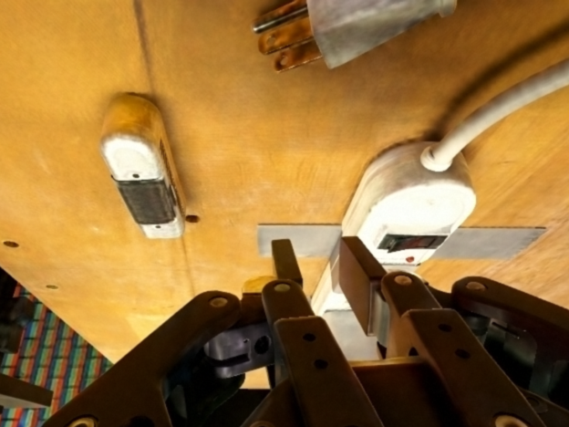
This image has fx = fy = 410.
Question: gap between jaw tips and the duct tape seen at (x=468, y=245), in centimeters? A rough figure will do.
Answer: 17 centimeters

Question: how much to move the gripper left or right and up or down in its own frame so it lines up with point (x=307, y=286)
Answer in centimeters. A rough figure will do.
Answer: right 3 centimeters / down 10 centimeters

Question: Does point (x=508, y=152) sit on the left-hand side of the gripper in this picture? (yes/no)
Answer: no

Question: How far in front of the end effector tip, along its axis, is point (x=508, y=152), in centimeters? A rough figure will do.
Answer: 5 centimeters

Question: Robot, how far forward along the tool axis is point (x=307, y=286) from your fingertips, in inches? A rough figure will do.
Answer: 6 inches

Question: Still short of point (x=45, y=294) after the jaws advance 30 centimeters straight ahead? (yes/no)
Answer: no

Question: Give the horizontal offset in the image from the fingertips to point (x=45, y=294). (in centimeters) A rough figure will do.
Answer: left 20 centimeters

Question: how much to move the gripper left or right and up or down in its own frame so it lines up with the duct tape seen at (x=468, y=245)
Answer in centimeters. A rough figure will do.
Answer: right 13 centimeters / down 4 centimeters

